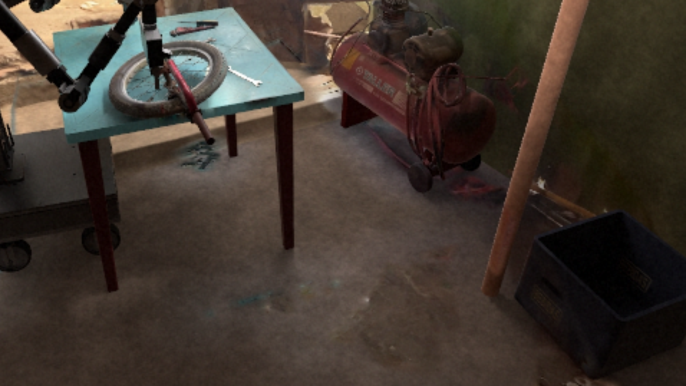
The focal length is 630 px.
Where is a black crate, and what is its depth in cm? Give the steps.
Pixel: (573, 294)
Endpoints: (534, 238), (675, 347)
Apparent size = √((675 - 534)² + (347 - 238)²) = 178 px
Actual size ≈ 59.6 cm
Distance from the camera = focal length · actual size / apparent size = 630 · 59.6 / 178 = 210.9 cm
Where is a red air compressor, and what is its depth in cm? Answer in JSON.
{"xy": [425, 108], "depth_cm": 267.8}
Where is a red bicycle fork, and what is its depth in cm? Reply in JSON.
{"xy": [180, 81], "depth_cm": 194.8}
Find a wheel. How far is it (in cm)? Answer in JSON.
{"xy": [116, 96], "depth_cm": 203.2}
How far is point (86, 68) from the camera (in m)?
1.771
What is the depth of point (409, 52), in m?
2.678
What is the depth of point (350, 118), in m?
3.265
